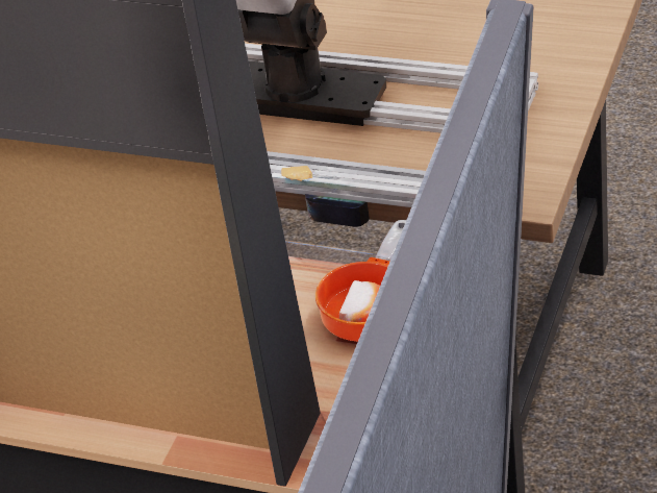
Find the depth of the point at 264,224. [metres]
1.4m
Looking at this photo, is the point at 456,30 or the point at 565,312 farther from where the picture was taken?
the point at 565,312
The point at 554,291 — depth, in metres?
2.3m
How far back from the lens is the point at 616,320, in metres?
2.4m
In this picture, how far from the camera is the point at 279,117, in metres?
2.0m
